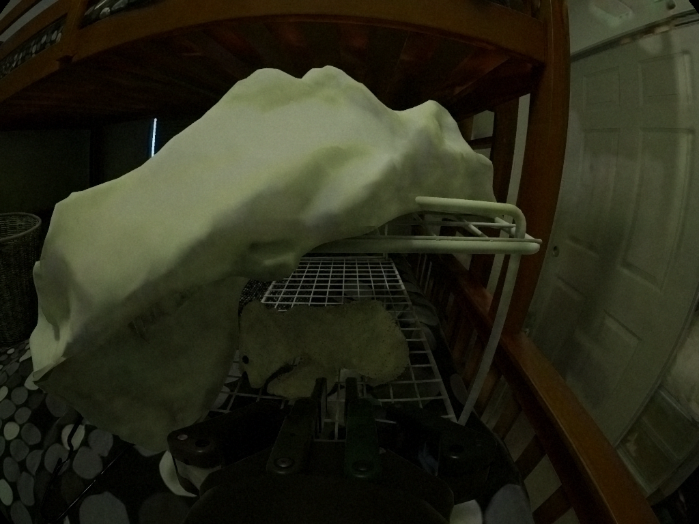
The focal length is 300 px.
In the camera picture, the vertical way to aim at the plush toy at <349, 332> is up.
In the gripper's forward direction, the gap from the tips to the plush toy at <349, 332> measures 3.6 inches.
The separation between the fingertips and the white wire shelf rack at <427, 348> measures 8.0 inches.
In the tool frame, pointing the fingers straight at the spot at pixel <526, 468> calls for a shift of 10.9 inches to the right and 8.9 inches down.
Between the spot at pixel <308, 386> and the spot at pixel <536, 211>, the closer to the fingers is the spot at pixel <308, 386>.
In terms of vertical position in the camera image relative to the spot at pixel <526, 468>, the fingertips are further up.
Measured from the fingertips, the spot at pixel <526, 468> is 15.2 inches away.
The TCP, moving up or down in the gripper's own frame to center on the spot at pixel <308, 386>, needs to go 1.2 inches down.
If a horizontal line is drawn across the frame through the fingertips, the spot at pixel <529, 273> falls above it.
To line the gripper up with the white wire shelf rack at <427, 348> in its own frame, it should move 4.2 inches to the right and 0.7 inches down.
